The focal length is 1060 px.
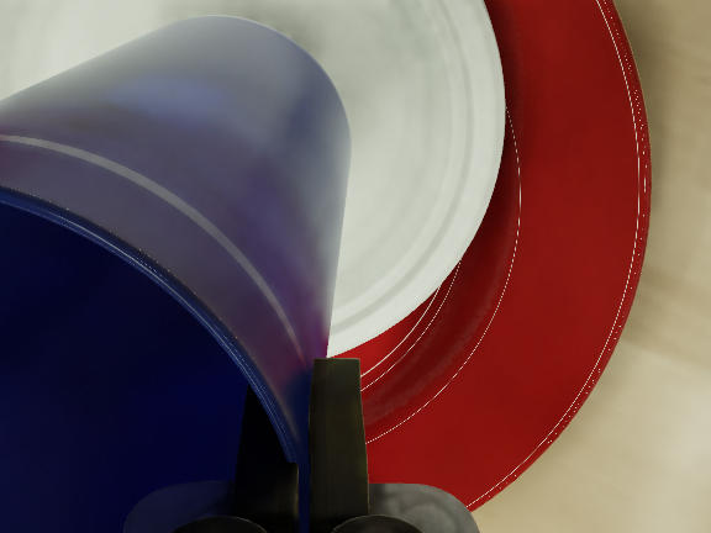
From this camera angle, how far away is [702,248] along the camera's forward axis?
1.035ft

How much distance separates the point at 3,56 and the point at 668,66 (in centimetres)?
18.1

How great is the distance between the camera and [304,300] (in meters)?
0.153

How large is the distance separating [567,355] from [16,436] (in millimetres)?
167

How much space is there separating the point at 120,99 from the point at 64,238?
0.090 metres

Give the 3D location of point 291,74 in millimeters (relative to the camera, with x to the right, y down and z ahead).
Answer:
(-14, -41, 225)

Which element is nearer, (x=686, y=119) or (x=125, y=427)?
(x=125, y=427)

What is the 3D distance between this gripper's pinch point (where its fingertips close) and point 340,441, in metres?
0.024

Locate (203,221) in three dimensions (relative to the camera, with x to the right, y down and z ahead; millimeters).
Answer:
(-19, -6, 134)

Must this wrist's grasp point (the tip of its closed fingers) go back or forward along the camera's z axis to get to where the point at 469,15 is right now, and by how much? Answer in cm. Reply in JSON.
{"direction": "forward", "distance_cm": 11.0}

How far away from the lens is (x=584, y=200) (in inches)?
11.44

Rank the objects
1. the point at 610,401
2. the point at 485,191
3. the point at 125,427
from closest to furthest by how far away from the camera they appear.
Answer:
the point at 125,427 < the point at 485,191 < the point at 610,401

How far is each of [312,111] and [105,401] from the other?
2.90 inches

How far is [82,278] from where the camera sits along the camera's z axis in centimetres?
24.2

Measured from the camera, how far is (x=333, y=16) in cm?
27.7

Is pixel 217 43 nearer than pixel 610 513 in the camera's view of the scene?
Yes

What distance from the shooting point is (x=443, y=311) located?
32.6 centimetres

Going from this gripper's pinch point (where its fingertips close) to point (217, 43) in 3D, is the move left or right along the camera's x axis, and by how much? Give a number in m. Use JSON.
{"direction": "left", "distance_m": 0.021}

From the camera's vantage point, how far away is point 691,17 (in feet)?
0.945

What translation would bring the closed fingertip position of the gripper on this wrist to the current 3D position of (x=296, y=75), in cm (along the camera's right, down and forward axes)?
(-0.6, -6.2, 7.7)

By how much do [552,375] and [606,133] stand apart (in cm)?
7.5

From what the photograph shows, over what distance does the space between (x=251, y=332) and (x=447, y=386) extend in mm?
206

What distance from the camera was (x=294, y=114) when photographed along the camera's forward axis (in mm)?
205

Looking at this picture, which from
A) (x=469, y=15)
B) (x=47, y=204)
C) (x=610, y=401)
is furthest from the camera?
(x=610, y=401)

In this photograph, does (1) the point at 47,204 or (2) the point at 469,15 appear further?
(2) the point at 469,15

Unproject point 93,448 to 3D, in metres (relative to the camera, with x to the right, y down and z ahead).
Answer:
(-0.051, 0.035, 0.205)

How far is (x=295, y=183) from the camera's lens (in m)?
0.178
